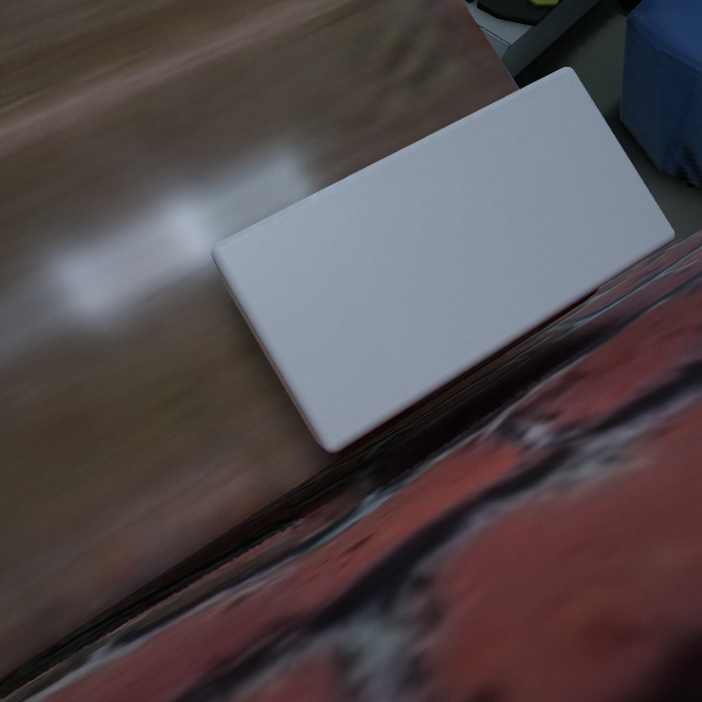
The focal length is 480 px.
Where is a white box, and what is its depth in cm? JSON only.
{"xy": [373, 275], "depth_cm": 14.5}
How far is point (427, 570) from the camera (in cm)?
9.6
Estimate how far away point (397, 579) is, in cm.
9.9
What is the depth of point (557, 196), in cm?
15.8
